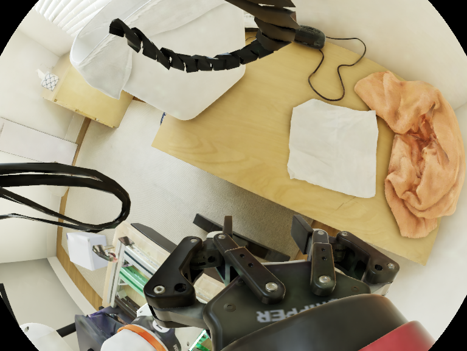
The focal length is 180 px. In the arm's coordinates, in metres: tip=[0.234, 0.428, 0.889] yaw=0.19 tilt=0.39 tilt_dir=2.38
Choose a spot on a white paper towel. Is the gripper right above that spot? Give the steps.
White paper towel: at (343, 166)
Where the gripper would land: (270, 203)
Error right in the picture ≈ 0.162 m
Error up in the picture ≈ 0.088 m
Picture right, in the arm's axes = (cos(yaw), sin(yaw)) = (cos(0.19), sin(0.19)) = (0.982, 0.189)
Picture up, in the arm's axes = (-sin(yaw), cos(yaw)) = (-0.189, 0.982)
Move = error right × picture right + error up × picture up = 0.162 × (0.982, 0.189) + 0.088 × (-0.189, 0.982) = (0.142, 0.117) m
Goal = tip + move = (0.234, 0.428) + (0.142, 0.117) = (0.376, 0.545) m
Length of the move = √(0.142² + 0.117²) = 0.184 m
Lined up (within 0.02 m)? 0.184 ≥ 0.02, so no
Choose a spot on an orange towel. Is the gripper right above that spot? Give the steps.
Orange towel: at (435, 154)
Where the gripper would land: (270, 203)
Error right in the picture ≈ 0.360 m
Error up in the picture ≈ 0.095 m
Picture right, in the arm's axes = (cos(yaw), sin(yaw)) = (cos(0.19), sin(0.19)) = (0.982, 0.189)
Picture up, in the arm's axes = (-sin(yaw), cos(yaw)) = (-0.189, 0.982)
Move = error right × picture right + error up × picture up = 0.360 × (0.982, 0.189) + 0.095 × (-0.189, 0.982) = (0.336, 0.161) m
Goal = tip + move = (0.234, 0.428) + (0.336, 0.161) = (0.570, 0.589) m
Length of the move = √(0.336² + 0.161²) = 0.373 m
Lined up (within 0.02 m)? 0.373 ≥ 0.02, so no
